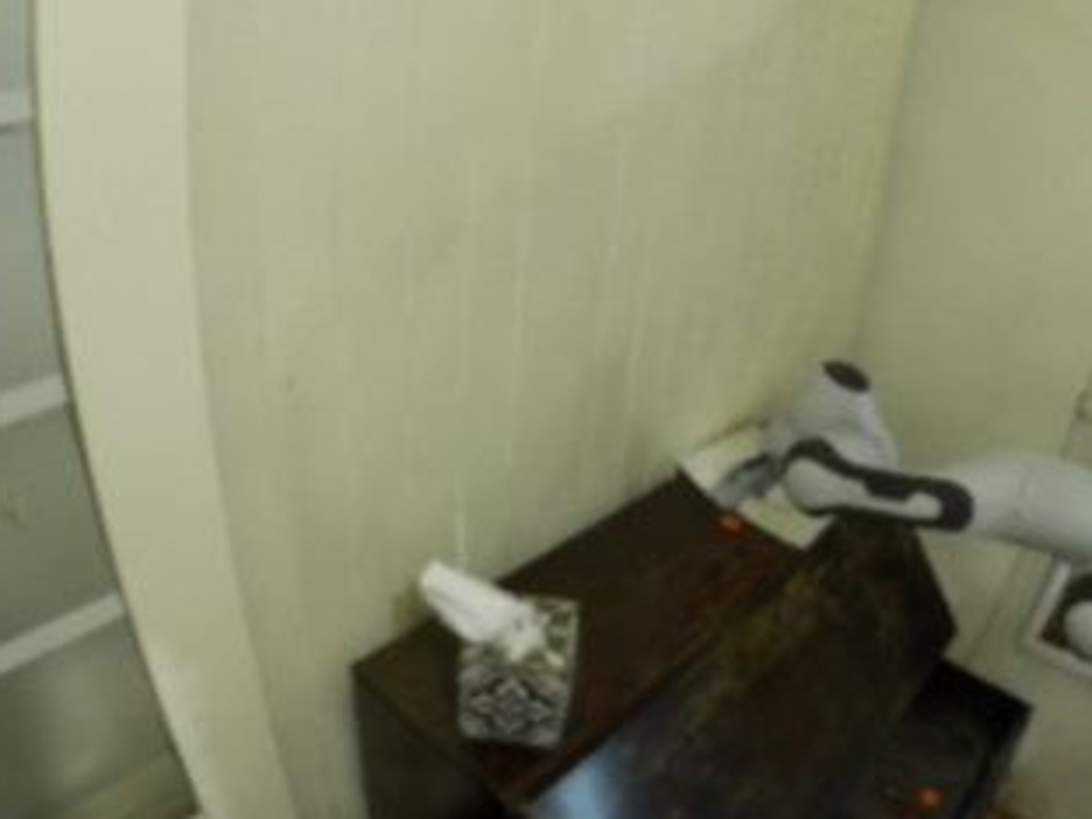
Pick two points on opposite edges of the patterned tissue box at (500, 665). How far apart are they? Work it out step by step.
Real span ≈ 11.8 cm
Endpoints: (458, 660), (573, 676)
Span in the image = √((573 - 458)² + (676 - 660)²) = 116 px
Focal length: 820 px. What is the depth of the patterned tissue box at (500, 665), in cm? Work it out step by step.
Depth = focal length · real span / span in the image = 820 · 11.8 / 116 = 83.4 cm
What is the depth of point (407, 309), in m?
0.816
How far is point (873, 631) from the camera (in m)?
1.283
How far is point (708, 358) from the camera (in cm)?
137.8
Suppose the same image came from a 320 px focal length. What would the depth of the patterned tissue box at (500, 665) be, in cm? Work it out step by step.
Depth = focal length · real span / span in the image = 320 · 11.8 / 116 = 32.6 cm
